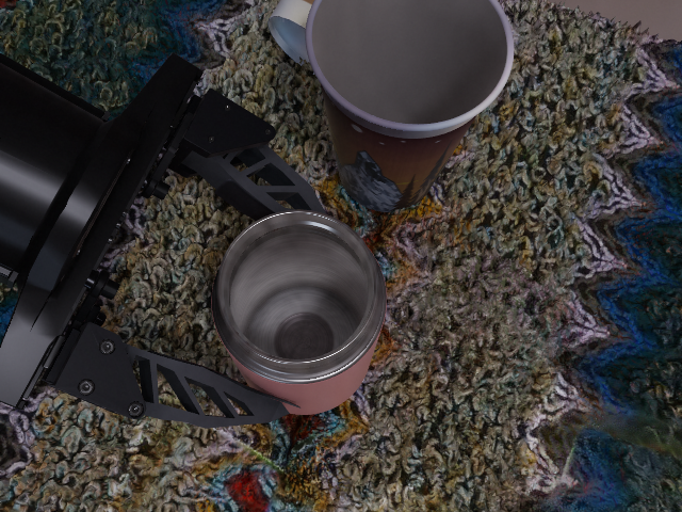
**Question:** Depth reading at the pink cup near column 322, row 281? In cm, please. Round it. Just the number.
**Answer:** 34

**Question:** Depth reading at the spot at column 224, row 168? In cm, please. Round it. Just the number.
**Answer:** 29

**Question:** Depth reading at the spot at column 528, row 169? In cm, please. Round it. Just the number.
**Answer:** 42

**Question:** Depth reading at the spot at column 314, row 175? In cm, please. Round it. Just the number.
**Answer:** 41

